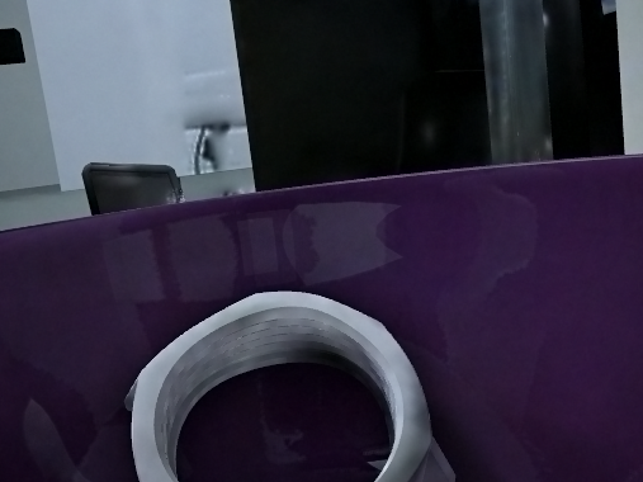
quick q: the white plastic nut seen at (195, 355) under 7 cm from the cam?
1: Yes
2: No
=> 2
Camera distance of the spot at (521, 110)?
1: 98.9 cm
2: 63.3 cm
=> 2
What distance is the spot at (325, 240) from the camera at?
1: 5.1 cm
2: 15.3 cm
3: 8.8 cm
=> 2
